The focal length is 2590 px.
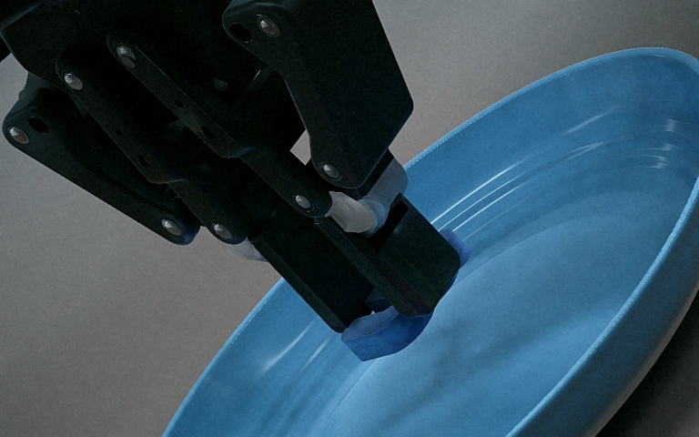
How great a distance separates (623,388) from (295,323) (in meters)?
0.182

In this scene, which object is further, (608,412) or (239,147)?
(239,147)

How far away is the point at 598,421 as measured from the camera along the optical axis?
580 millimetres

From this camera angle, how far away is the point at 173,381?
0.850 meters

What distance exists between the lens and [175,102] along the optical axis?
0.622 metres

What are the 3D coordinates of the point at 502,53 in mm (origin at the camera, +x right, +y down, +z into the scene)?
(51, -55, 859)

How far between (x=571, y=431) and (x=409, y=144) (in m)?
0.295

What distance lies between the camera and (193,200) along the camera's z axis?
2.160 ft

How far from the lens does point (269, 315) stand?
0.746 metres

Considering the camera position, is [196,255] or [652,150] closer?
[652,150]

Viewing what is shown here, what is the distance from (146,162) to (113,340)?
291 millimetres

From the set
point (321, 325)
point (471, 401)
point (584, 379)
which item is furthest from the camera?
point (321, 325)

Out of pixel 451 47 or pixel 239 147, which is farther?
pixel 451 47

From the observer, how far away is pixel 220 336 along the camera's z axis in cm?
85.0

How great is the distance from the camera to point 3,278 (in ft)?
3.658

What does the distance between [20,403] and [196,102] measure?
36.1cm

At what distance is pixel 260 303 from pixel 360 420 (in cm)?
6.9

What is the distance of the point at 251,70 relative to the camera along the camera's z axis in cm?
62.6

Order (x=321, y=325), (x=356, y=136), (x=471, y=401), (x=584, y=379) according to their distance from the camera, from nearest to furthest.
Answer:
1. (x=584, y=379)
2. (x=356, y=136)
3. (x=471, y=401)
4. (x=321, y=325)

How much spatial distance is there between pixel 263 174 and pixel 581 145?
11.7 cm

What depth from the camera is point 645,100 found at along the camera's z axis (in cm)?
68.9

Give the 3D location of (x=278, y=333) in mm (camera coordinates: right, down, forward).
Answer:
(-20, 33, 745)

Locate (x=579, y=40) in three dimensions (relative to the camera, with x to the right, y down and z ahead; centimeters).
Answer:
(7.2, -5.6, 81.5)
